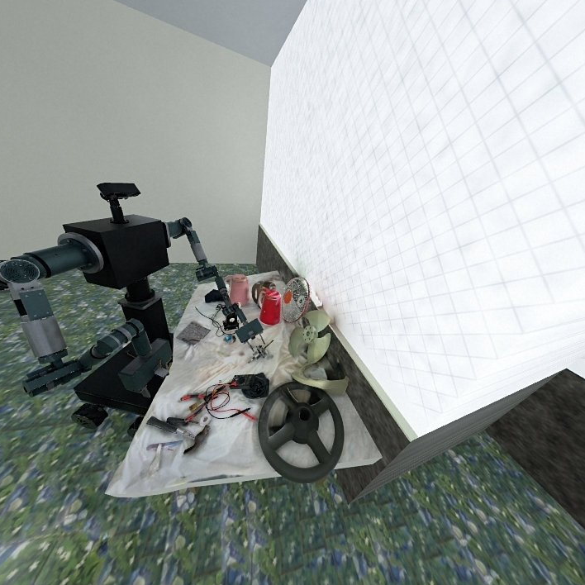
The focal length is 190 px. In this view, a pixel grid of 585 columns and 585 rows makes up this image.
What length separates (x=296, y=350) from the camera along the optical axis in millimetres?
1242

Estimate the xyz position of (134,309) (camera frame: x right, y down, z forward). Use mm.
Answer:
(-871, 91, 1058)

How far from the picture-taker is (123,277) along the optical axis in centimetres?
88.4

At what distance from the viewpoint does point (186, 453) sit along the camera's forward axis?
0.754 meters

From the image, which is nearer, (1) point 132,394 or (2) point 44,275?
(2) point 44,275

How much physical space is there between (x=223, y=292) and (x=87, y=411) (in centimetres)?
105.8

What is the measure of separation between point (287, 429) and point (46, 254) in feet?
3.643

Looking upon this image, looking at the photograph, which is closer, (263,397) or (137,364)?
(137,364)

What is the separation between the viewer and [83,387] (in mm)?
1196

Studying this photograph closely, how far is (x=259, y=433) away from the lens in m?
0.843

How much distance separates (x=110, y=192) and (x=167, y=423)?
972 mm

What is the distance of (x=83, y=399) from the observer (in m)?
1.231

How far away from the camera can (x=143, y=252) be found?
3.122ft

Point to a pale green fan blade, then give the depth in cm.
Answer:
(316,354), 114.1 cm

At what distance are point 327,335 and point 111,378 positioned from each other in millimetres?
1415

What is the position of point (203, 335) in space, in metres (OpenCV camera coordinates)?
(-0.580, 0.282, 1.251)

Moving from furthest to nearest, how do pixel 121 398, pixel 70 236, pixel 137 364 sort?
pixel 121 398 > pixel 70 236 > pixel 137 364

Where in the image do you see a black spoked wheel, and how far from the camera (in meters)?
(305, 413), 0.909 meters

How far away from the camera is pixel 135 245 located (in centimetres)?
90.4

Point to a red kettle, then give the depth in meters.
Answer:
[270, 311], 1.381 meters
